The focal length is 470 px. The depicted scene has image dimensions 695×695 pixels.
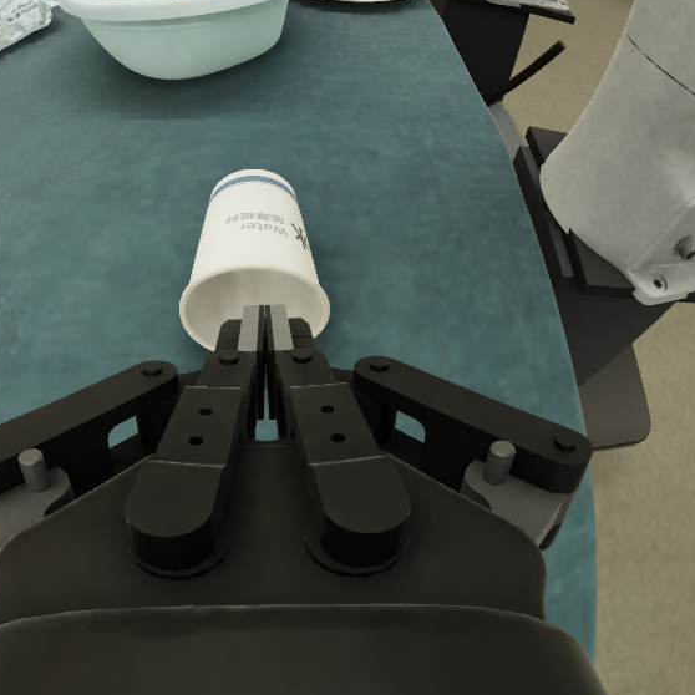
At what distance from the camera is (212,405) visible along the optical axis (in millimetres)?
86

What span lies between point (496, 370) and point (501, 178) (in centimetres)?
16.7

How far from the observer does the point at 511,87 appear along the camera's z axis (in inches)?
24.75

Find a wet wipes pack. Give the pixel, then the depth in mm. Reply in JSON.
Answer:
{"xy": [18, 11], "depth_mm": 342}

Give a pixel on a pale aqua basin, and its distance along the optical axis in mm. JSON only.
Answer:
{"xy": [227, 30], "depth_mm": 318}

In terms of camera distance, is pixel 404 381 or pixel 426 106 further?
pixel 426 106

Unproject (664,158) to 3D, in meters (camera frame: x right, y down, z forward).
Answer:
(0.211, -0.102, 0.241)

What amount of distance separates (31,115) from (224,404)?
0.416 meters

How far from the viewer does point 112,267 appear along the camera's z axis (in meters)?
0.266

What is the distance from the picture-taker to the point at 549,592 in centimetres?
21.9

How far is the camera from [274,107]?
35.6 centimetres

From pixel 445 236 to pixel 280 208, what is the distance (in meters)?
0.131

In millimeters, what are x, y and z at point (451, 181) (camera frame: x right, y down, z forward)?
(83, -122, 339)

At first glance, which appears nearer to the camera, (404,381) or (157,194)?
(404,381)

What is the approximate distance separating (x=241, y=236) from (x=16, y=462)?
159mm

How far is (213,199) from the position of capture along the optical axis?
0.243 m

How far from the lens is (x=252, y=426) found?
11.8 centimetres

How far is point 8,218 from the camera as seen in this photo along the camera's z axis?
0.884ft
